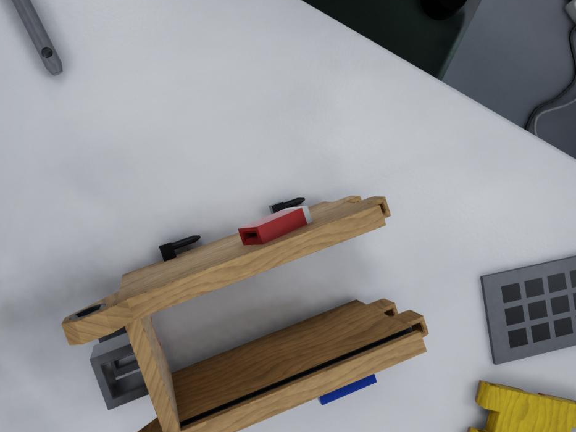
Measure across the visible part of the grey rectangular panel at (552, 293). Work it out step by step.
True size ≈ 6.3 cm
Edge pixels: (545, 262), (564, 348)
Size in pixels = √((564 - 545)² + (348 - 262)²) = 88 px
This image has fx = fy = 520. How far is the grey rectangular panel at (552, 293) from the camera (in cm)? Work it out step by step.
Distance from the camera = focal length × true size / size in pixels = 520 × 6.3 / 88 = 37.2 cm
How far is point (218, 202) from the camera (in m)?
0.329
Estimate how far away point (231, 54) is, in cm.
32.9
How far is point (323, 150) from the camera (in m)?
0.339
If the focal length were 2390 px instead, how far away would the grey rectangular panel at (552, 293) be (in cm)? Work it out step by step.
Distance from the camera = focal length × true size / size in pixels = 2390 × 6.3 / 88 = 171.1 cm
